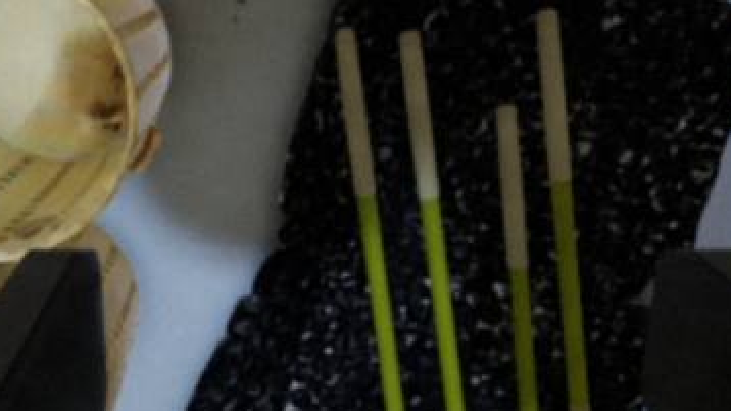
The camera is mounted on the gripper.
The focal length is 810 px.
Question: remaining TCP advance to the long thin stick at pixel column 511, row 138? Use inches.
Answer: 8.1

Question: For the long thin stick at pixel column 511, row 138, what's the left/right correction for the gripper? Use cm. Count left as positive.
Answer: -7.7

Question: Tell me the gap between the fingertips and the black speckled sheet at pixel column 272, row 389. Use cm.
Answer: 24.7

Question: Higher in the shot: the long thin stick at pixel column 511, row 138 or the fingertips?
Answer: the long thin stick at pixel column 511, row 138

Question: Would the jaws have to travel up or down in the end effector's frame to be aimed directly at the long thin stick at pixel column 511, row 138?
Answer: down

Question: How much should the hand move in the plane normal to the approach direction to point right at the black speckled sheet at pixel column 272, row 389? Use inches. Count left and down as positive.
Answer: 0.4, 5.7

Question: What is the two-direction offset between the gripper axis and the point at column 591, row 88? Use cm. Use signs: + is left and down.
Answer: -10.7, 2.4

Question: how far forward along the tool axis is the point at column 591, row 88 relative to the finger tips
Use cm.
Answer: 21.1

